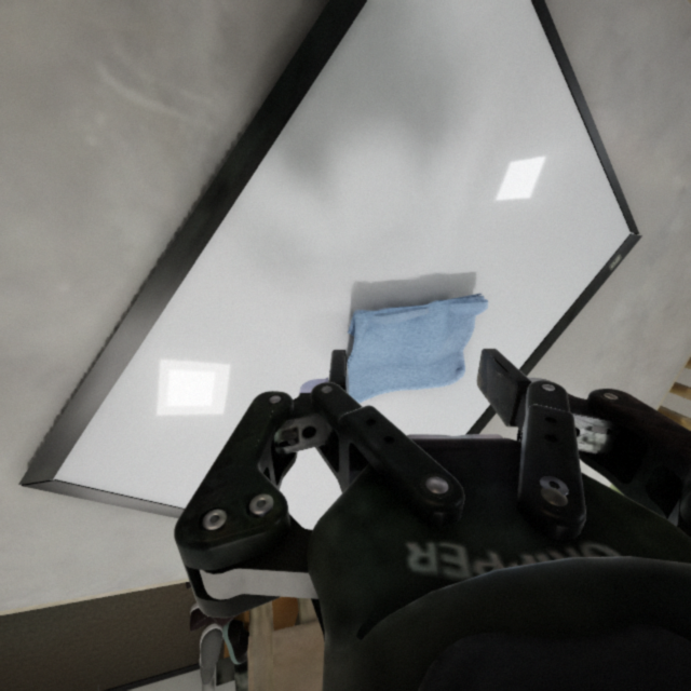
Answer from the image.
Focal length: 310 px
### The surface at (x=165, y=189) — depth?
23.3 centimeters

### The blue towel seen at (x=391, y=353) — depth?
32.6 centimeters

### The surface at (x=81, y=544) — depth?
31.6 centimeters

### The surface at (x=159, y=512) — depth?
31.6 centimeters

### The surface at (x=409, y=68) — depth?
24.7 centimeters

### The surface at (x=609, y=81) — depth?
32.9 centimeters

